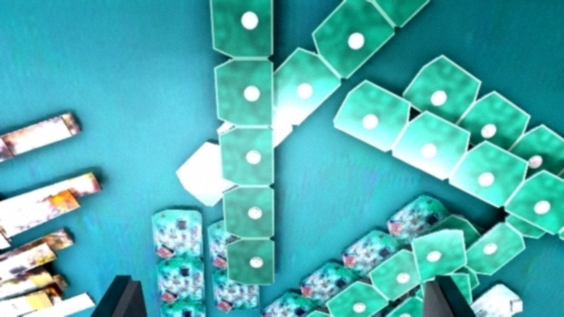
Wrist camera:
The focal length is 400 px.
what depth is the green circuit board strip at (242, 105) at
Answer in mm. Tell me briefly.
168 millimetres.
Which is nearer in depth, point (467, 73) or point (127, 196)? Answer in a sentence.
That would be point (467, 73).
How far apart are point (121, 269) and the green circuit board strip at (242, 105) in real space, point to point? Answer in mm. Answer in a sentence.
That's roughly 115 millimetres.
